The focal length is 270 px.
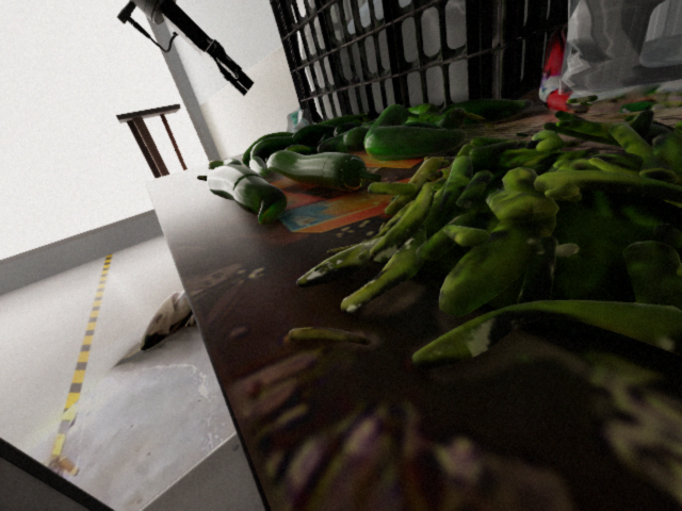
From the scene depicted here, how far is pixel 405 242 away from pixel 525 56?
39.5cm

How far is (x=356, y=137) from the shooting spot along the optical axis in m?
0.28

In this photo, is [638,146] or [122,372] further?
[122,372]

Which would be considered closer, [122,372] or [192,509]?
[192,509]

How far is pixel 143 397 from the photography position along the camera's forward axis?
3.281 ft

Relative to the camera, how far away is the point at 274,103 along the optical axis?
4.610 ft

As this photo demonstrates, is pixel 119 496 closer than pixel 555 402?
No

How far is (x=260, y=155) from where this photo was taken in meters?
0.34

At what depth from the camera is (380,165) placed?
21.9cm

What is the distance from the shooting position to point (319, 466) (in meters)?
0.04

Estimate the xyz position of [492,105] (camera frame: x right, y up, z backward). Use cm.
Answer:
(15.4, 15.1, -27.2)

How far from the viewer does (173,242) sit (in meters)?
0.16

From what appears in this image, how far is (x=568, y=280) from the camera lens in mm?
60

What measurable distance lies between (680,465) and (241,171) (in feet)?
0.67

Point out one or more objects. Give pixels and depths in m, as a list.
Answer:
- straight green pepper (269,200): 0.154 m
- green pepper strip (394,273): 0.074 m
- black plastic crate (496,53): 0.276 m

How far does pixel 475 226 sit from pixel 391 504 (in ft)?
0.23

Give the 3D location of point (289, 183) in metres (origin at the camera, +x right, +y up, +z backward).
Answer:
(-0.045, 0.062, -0.232)

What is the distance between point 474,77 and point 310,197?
27.2 cm
